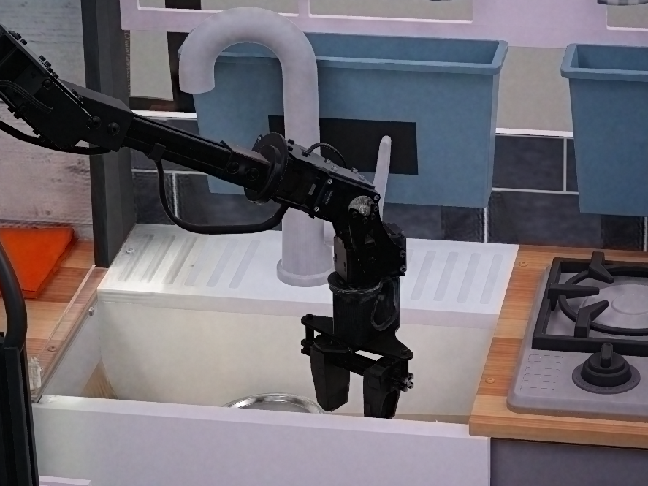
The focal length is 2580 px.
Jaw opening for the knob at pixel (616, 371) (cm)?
3cm

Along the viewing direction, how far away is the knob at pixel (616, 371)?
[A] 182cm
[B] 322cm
A

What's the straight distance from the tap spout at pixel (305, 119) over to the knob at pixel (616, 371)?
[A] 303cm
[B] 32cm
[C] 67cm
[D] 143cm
B

